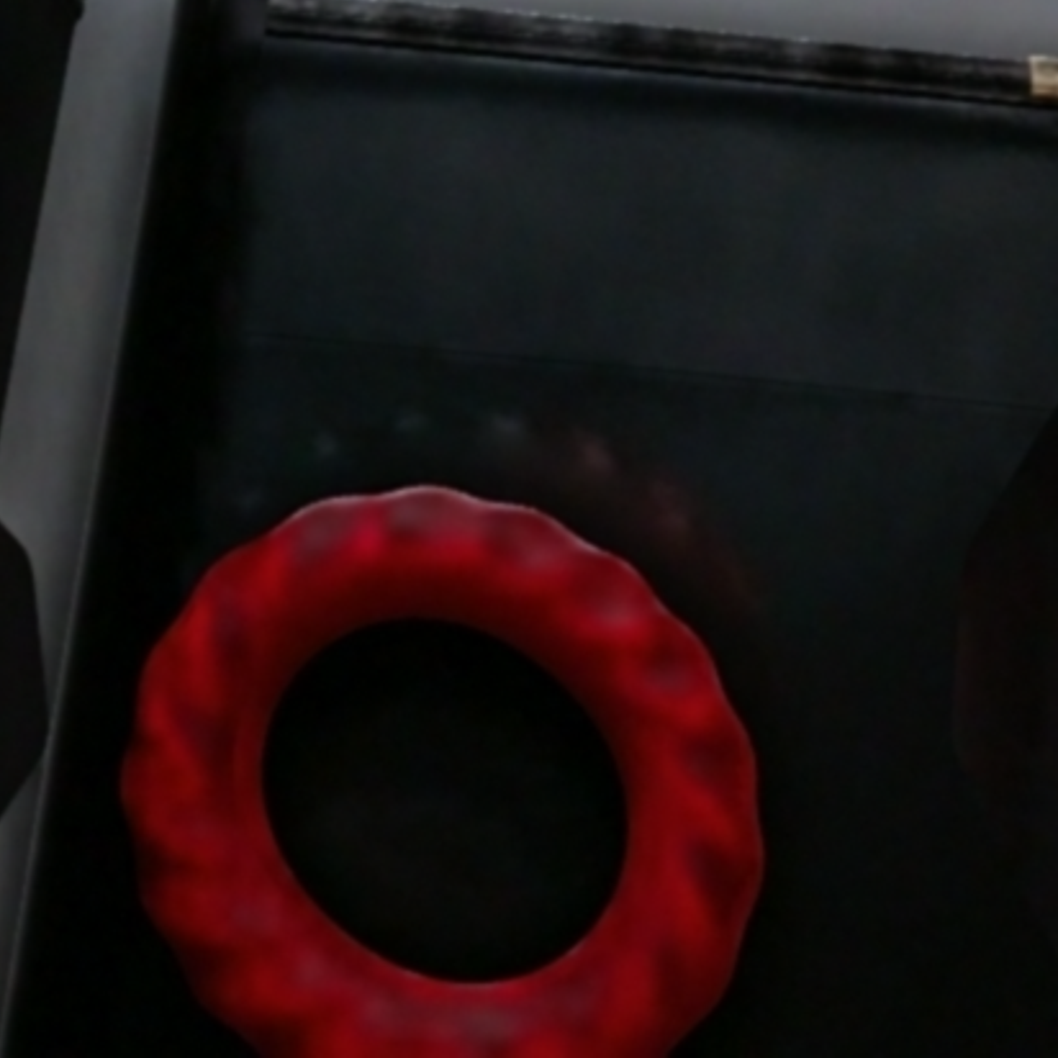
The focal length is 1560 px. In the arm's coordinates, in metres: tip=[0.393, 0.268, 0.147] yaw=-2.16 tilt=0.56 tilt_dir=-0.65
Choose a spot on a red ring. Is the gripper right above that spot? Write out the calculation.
Red ring: pixel (301, 982)
Where the gripper would land: (506, 762)
Offset right in the picture ≈ -0.022 m
Offset up in the picture ≈ -0.026 m
Picture right, in the arm's axes = (cos(yaw), sin(yaw)) = (cos(-2.16), sin(-2.16)) = (-0.556, -0.831)
Picture up, in the arm's axes = (-sin(yaw), cos(yaw)) = (0.831, -0.556)
Move = offset right * picture right + offset up * picture up = -0.022 * (-0.556, -0.831) + (-0.026) * (0.831, -0.556) = (-0.009, 0.033) m
Target = tip + move = (0.393, 0.268) + (-0.009, 0.033) = (0.384, 0.301) m
Distance to move = sqrt((-0.009)^2 + 0.033^2) = 0.034 m
Lined up (within 0.02 m)? 0.034 >= 0.02, so no
